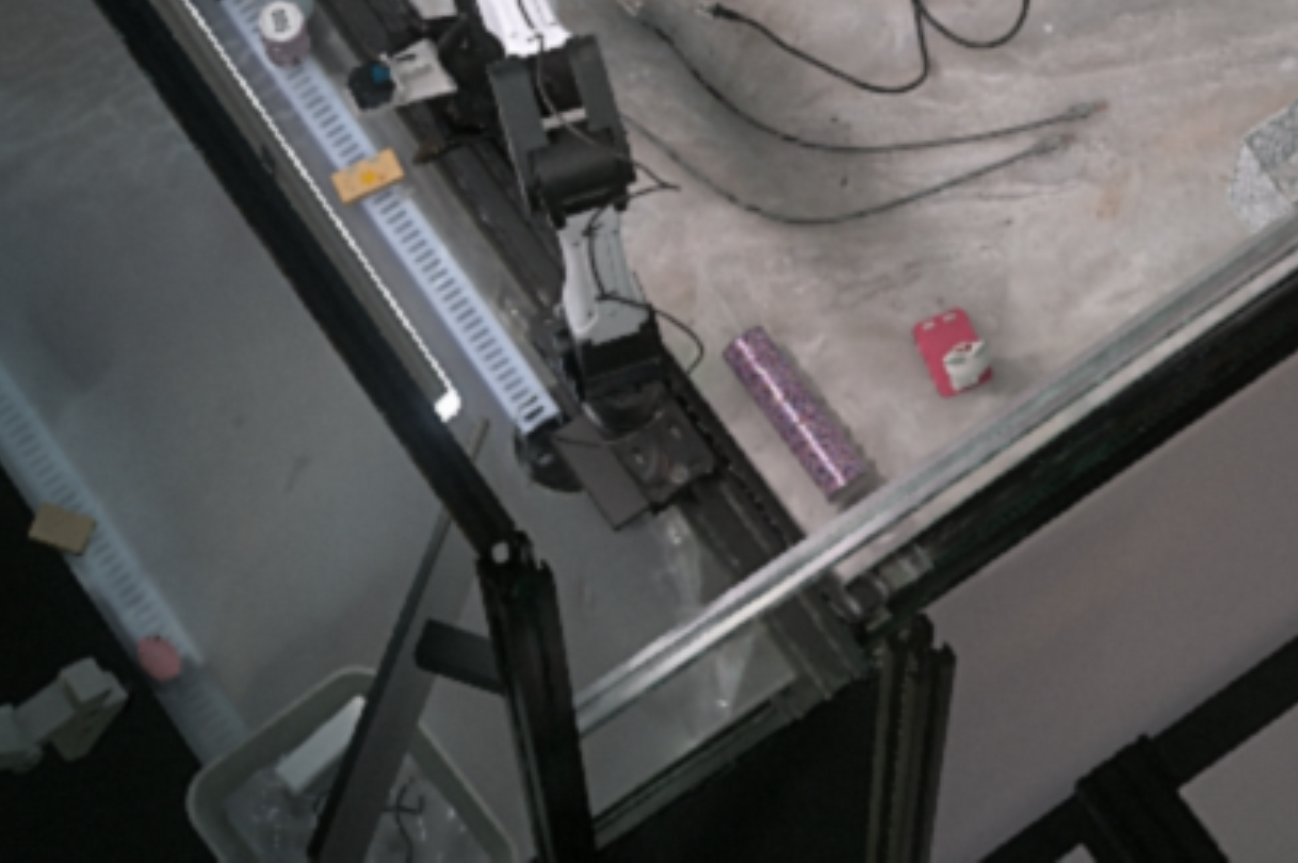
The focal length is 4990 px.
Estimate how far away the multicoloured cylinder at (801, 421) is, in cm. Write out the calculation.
Physical size ~ 17.0 cm
Opposite edges: (738, 336), (853, 492)
Size in pixels = sqrt((853 - 738)**2 + (492 - 336)**2) = 194 px
Depth = focal length * physical size / size in pixels = 4990 * 17.0 / 194 = 437.3 cm
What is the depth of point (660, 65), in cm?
447.4
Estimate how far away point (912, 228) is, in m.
4.432
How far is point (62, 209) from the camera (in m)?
4.392
